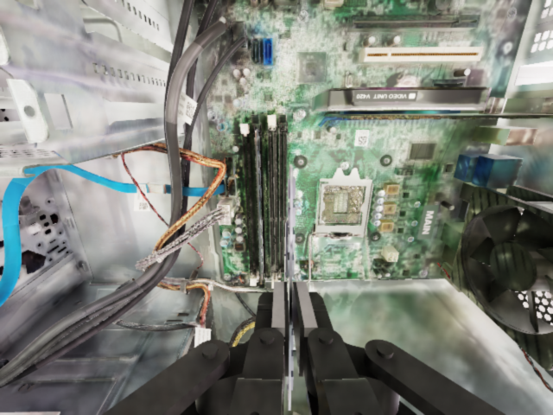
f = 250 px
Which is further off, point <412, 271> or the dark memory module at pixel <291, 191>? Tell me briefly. It would be point <412, 271>.
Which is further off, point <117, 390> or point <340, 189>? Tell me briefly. It would be point <340, 189>.
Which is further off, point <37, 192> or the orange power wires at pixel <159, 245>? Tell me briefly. It would be point <37, 192>.
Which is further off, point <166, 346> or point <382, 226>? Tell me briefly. It would be point <382, 226>.
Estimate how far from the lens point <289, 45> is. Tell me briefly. I'd estimate 191 millimetres.
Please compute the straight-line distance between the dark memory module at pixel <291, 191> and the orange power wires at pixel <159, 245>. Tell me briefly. The distance is about 128 millimetres.
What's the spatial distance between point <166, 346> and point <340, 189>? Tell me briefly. approx 192 millimetres
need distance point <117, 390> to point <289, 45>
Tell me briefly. About 266 millimetres, straight-line.
